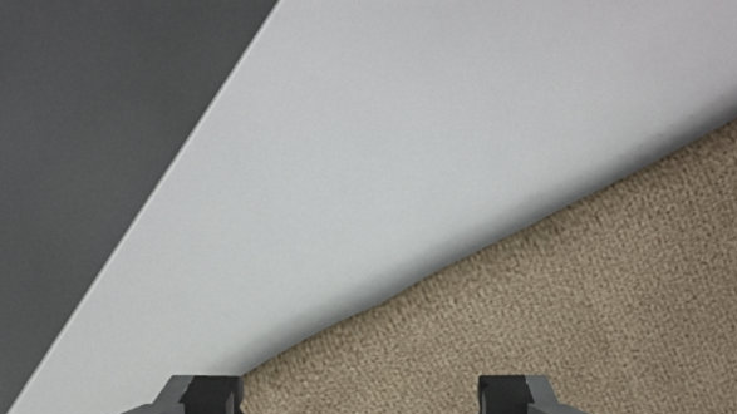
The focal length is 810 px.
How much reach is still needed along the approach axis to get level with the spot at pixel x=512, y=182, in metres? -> 0.184 m.
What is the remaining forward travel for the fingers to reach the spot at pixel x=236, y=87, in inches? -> 7.0 in.
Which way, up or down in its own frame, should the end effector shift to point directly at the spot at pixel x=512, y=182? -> Up.
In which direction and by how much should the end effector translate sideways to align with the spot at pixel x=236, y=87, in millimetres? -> 60 mm to the left.
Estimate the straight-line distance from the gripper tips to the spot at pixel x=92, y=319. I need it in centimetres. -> 22.5 cm.
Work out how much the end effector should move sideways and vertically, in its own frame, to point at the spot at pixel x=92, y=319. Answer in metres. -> 0.129 m to the left and 0.044 m down.
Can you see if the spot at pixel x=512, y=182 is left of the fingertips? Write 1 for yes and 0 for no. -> 0
